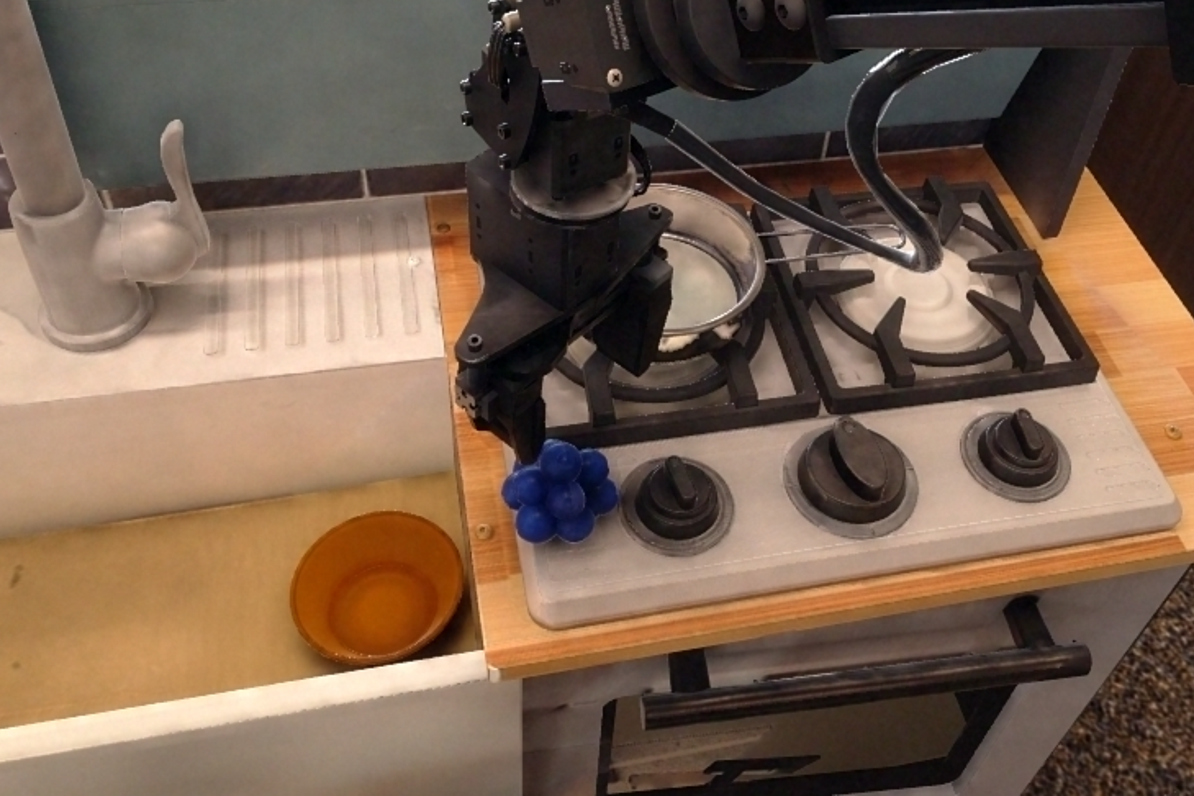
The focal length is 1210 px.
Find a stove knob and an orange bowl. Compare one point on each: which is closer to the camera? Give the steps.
Stove knob: at (845, 469), depth ≈ 50.8 cm
Orange bowl: at (351, 575), depth ≈ 58.8 cm
Comparison: 50.8 < 58.8
Closer: stove knob
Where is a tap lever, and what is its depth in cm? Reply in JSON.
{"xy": [161, 259], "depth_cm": 53.9}
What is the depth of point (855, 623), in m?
0.56
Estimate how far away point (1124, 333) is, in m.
0.62
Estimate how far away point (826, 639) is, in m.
0.56
